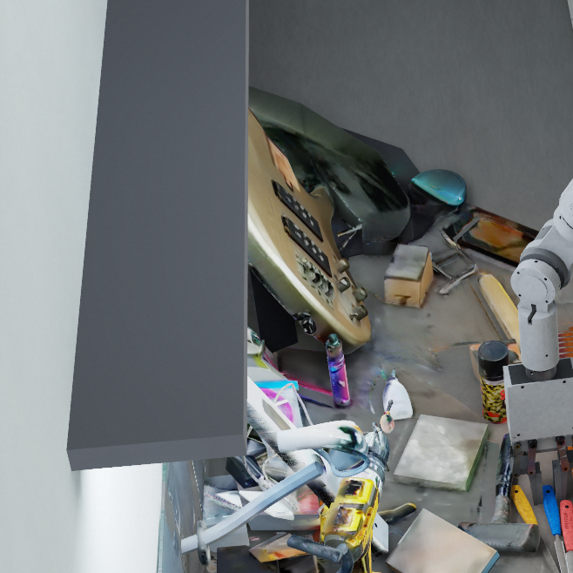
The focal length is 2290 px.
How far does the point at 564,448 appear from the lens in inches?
113.17

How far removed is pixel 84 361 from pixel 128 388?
0.191 feet

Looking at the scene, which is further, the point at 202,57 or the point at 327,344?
the point at 327,344

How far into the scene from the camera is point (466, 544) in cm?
284.8

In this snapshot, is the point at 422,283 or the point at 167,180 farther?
the point at 422,283

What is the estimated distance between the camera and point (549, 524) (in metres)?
2.909

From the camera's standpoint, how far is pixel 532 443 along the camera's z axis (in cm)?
286.4

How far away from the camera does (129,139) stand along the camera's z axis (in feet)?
7.535

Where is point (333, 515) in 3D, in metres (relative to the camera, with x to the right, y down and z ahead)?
(0.056, 0.268, 2.683)

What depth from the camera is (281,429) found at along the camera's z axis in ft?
9.104

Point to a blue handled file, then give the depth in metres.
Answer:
[550,506], 2.927 metres

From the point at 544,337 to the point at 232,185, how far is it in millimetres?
661

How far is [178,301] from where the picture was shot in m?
2.092

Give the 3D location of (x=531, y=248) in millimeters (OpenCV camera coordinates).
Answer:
(293, -45, 2734)

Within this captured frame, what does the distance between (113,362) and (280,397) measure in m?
1.061

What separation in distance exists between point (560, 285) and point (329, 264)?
21.63 inches

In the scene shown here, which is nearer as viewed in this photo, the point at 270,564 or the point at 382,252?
the point at 270,564

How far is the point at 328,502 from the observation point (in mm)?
2836
